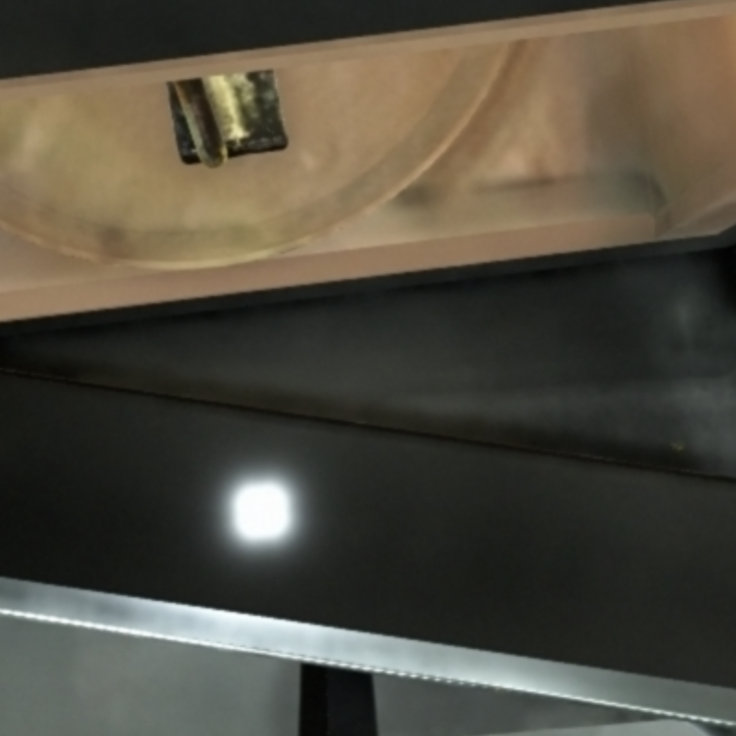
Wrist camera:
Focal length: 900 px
depth excess of pixel <692, 208> over pixel <91, 394>: 224 millimeters
camera-to-pixel <269, 450> distance: 115 millimeters
camera-to-pixel <10, 49> distance: 137 millimeters
camera range to pixel <513, 718>: 419 millimeters
depth margin pixel <686, 294> over pixel <428, 518>: 327 millimeters
